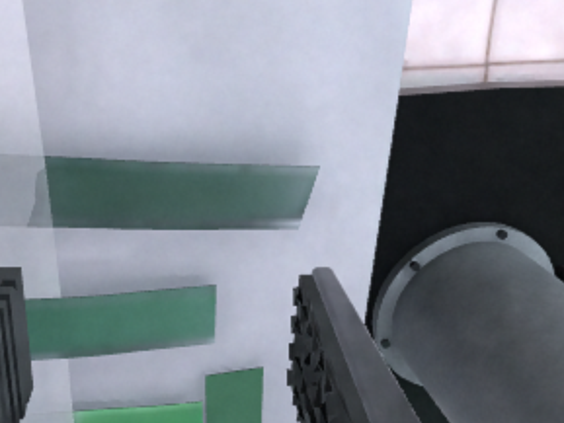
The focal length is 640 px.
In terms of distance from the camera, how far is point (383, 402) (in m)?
0.079

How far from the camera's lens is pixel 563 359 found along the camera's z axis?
57.5cm

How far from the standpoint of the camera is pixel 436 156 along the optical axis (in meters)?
0.695

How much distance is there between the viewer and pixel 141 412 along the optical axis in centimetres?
18.5

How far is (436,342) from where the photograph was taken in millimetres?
674

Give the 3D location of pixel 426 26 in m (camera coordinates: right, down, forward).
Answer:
(0.142, -0.190, 0.684)

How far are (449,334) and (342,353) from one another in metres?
0.600

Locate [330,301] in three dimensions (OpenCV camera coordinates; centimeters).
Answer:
(0.6, 1.3, 9.8)

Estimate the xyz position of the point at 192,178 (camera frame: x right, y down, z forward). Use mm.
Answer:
(-22, -8, 155)

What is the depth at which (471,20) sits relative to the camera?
0.696m

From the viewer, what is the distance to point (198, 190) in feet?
0.516

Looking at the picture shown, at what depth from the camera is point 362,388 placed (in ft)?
0.267

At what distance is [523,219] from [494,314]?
0.540ft

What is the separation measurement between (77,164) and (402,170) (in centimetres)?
57.0

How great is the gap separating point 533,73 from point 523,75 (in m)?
0.011

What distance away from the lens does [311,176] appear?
0.534 ft
